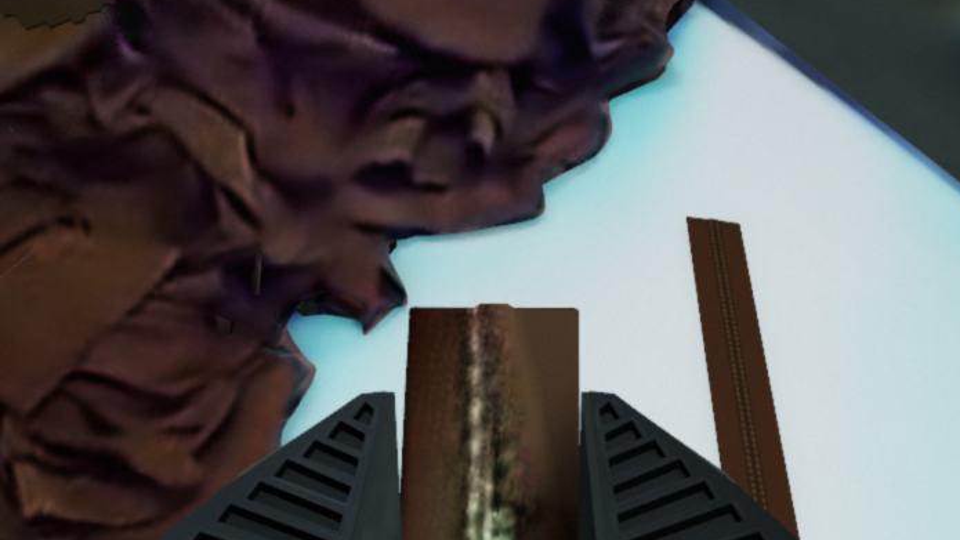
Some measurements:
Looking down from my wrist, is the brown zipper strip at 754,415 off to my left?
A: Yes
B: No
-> B
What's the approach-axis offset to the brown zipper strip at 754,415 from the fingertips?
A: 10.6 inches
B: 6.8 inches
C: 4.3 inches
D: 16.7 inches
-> A
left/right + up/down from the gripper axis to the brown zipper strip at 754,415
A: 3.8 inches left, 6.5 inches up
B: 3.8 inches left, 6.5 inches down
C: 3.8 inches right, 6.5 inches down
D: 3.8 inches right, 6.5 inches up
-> C
